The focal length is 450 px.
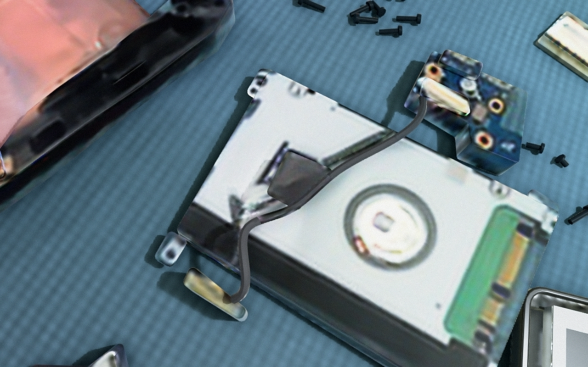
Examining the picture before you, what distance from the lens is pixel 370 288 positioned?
0.14 metres

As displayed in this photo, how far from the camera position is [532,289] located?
0.477 ft

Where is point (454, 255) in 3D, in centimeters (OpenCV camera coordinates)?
(5.1, 2.3, 14.2)

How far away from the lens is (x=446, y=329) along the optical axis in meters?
0.14

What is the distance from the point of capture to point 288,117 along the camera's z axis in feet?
0.52

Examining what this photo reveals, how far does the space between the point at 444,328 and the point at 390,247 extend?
0.095 ft

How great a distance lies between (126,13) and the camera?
0.18 meters

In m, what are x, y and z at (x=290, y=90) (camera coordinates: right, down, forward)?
(-0.001, -0.034, 0.163)

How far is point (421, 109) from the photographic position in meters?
0.16

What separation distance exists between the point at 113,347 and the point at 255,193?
0.208ft

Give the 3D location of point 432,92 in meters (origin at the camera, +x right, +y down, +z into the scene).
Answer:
(0.050, -0.033, 0.161)

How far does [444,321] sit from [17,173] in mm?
140

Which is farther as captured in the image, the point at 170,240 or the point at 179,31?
the point at 179,31

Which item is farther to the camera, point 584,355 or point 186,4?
point 186,4

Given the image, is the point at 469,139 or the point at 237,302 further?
the point at 469,139

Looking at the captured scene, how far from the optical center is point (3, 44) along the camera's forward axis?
167mm

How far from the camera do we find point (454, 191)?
149 mm

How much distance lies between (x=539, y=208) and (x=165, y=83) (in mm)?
138

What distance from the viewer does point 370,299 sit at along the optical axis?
13.8 cm

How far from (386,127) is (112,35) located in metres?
0.11

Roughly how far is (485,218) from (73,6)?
0.566 feet
